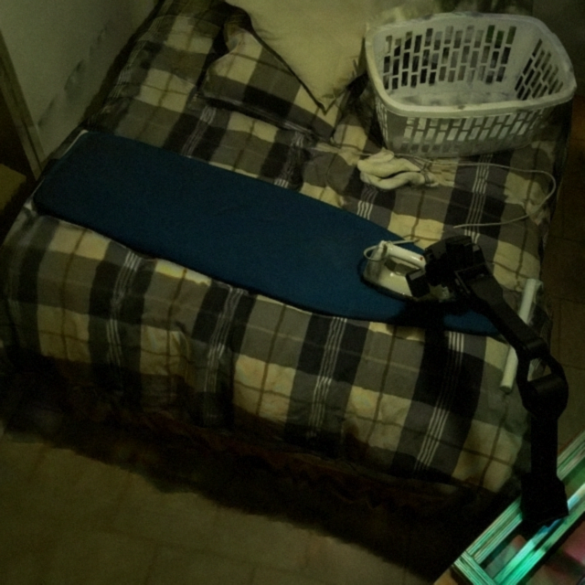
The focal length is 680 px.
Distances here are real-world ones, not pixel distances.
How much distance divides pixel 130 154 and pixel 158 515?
112.6 cm

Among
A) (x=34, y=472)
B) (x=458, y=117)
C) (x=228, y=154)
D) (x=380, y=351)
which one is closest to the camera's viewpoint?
(x=380, y=351)

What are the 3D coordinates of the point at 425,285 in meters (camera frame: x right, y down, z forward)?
(0.309, -0.016, 1.589)

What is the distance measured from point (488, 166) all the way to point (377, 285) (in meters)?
0.616

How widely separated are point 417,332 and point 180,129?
0.974 metres

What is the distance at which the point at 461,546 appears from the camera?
2152 millimetres

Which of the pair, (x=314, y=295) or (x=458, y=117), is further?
(x=458, y=117)

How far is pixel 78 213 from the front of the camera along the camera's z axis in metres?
1.881

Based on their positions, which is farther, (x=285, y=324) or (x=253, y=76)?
(x=253, y=76)

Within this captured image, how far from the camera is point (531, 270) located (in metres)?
1.932

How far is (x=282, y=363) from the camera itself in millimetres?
1751

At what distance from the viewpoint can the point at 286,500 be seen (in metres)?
2.211

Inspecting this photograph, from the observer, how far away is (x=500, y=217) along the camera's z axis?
1976 millimetres

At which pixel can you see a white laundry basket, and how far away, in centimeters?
[469,112], 190.9 centimeters

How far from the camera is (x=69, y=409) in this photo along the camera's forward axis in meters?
2.156

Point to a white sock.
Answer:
(384,162)

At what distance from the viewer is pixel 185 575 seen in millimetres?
2076

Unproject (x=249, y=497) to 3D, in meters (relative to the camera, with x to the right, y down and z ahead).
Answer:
(-0.140, 0.664, 2.211)

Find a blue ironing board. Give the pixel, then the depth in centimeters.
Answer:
[123,200], 191.3 centimeters

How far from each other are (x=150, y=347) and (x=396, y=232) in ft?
2.488
